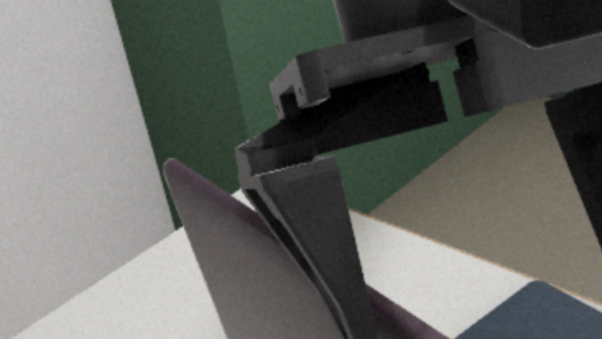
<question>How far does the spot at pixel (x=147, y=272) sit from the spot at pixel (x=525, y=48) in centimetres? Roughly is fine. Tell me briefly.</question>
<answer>Somewhere around 54 cm.</answer>
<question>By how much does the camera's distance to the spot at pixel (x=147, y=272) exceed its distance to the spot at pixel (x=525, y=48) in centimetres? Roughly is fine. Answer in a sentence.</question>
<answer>My estimate is 49 cm.</answer>
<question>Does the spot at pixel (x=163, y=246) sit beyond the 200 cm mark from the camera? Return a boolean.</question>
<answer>False</answer>
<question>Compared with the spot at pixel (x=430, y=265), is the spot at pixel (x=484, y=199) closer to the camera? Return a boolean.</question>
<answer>False</answer>
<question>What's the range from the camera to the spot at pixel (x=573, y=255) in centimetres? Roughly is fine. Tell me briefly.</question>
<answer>180 cm from the camera.</answer>
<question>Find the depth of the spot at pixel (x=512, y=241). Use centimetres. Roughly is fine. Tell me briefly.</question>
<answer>About 188 cm.</answer>
